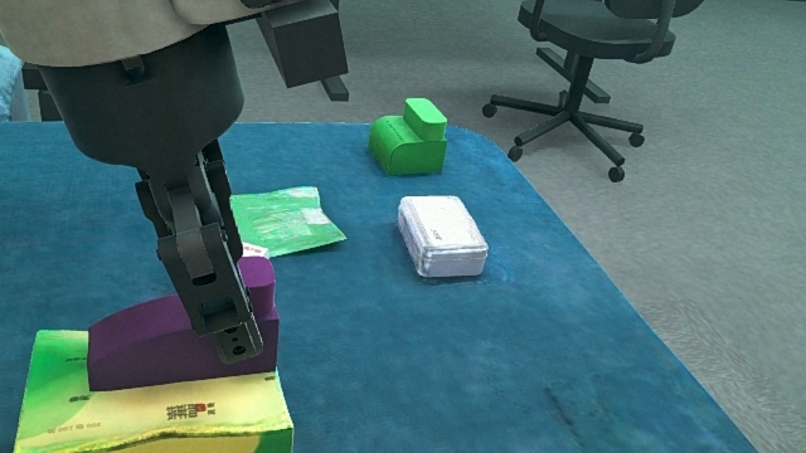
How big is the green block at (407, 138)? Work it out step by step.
Physical size ≈ 8.2 cm
Edges: (407, 99), (407, 173)
Size in the image = 173 − 99 = 74 px
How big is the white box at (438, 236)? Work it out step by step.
Physical size ≈ 7.3 cm
Edges: (403, 236), (482, 236)
Size in the image = 482 − 403 = 79 px
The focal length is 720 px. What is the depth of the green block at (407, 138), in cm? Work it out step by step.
Distance = focal length × physical size ÷ size in the image = 720 × 8.2 ÷ 74 = 79.8 cm
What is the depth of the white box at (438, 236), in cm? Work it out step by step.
Distance = focal length × physical size ÷ size in the image = 720 × 7.3 ÷ 79 = 66.5 cm
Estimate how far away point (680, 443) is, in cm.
50.0
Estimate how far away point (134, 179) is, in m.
0.68
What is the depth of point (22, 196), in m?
0.63
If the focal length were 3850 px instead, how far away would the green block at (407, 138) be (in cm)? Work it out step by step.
Distance = focal length × physical size ÷ size in the image = 3850 × 8.2 ÷ 74 = 426.6 cm
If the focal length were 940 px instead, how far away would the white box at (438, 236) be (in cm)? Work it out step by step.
Distance = focal length × physical size ÷ size in the image = 940 × 7.3 ÷ 79 = 86.9 cm
